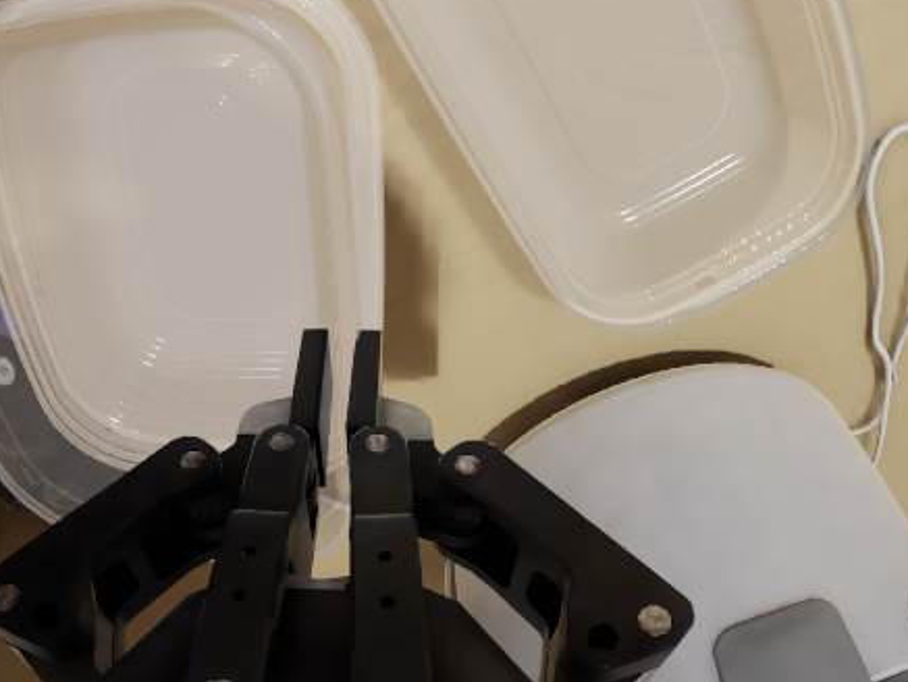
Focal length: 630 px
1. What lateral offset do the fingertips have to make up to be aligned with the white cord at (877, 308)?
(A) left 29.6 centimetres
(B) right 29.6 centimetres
B
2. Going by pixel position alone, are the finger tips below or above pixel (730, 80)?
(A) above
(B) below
B
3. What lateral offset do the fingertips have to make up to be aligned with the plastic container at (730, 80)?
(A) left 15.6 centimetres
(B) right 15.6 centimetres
B
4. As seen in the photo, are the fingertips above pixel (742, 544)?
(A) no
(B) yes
B
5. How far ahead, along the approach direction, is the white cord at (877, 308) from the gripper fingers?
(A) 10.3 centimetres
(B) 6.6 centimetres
A
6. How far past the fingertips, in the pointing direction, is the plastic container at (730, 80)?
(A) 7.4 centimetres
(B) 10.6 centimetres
B
